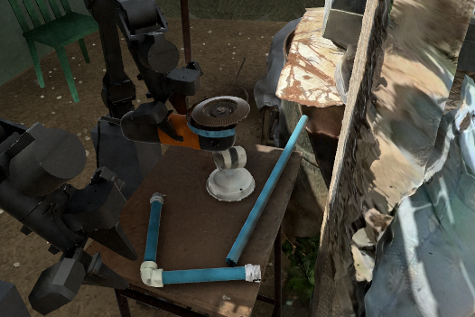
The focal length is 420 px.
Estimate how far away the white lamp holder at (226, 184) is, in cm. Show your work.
Physical span ≈ 9.8 cm
Edge pixels: (206, 181), (247, 170)
Span in the image = √((247 - 206)² + (181 - 170)²) = 42 px
Depth = focal length · physical span / span in the image = 420 · 9.8 / 42 = 98.0 cm
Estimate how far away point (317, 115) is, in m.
1.288
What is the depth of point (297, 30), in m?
1.462
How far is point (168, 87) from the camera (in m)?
0.797
